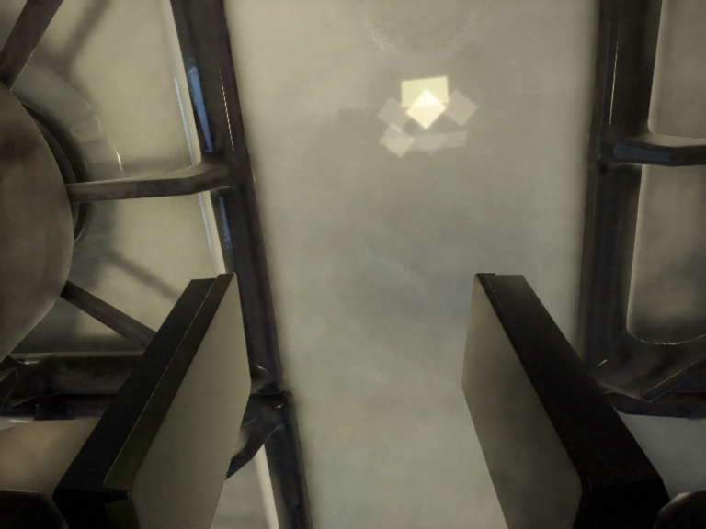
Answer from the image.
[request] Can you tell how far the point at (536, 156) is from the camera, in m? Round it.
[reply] Its depth is about 0.20 metres.
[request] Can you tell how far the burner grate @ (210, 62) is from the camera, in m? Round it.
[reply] Its depth is about 0.19 metres.
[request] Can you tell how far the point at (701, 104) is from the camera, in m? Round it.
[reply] Its depth is about 0.21 metres.
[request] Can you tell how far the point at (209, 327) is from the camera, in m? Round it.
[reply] Its depth is about 0.06 metres.
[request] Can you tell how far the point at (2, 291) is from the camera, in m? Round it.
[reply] Its depth is about 0.15 metres.
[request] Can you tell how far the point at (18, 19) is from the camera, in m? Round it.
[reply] Its depth is about 0.17 metres.
